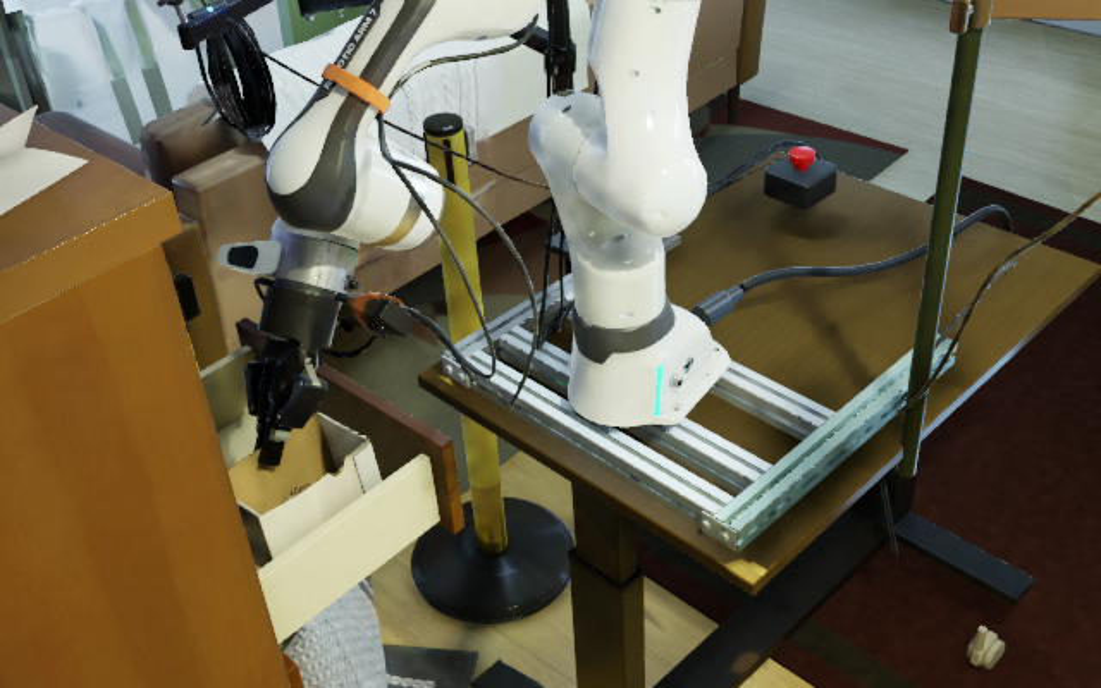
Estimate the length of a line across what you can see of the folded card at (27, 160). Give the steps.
Real span ≈ 5.4 cm
Edges: (5, 123), (44, 188)
Apparent span = √((44 - 5)² + (188 - 123)²) = 76 px
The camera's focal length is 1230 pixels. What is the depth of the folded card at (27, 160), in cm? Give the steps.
Distance from the camera = focal length × real span / apparent span = 1230 × 5.4 / 76 = 87.4 cm
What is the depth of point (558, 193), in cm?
141.3
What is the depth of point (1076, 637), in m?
2.331
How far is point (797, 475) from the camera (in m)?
1.467
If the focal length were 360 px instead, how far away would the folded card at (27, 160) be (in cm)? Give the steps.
Distance from the camera = focal length × real span / apparent span = 360 × 5.4 / 76 = 25.6 cm
